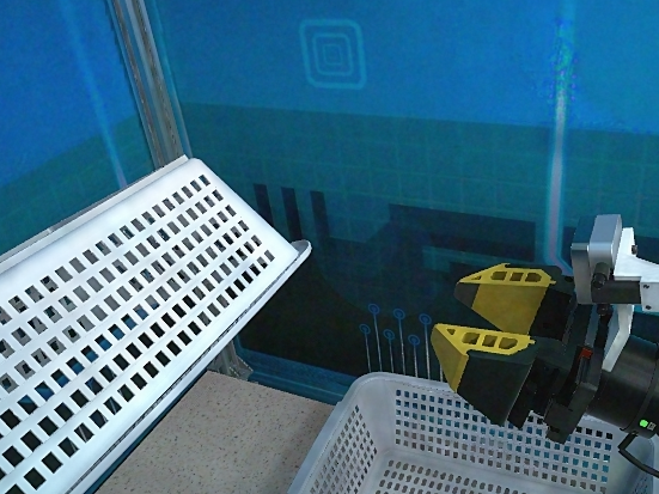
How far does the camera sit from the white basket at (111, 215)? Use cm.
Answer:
around 41.1 cm
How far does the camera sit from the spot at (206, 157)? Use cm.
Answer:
around 91.6 cm
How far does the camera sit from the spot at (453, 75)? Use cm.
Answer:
around 69.3 cm
